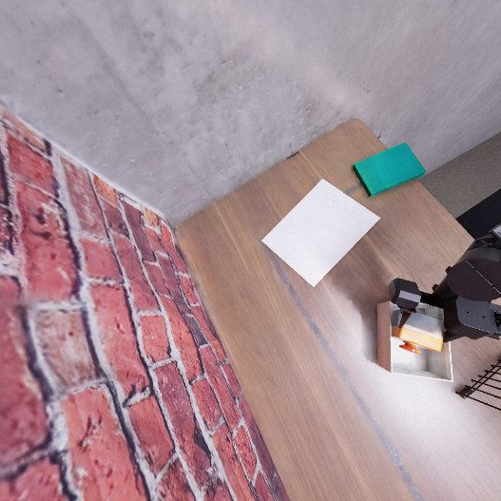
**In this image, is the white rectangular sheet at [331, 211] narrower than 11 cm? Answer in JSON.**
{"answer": false}

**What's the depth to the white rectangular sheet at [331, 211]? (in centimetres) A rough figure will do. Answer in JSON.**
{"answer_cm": 61}

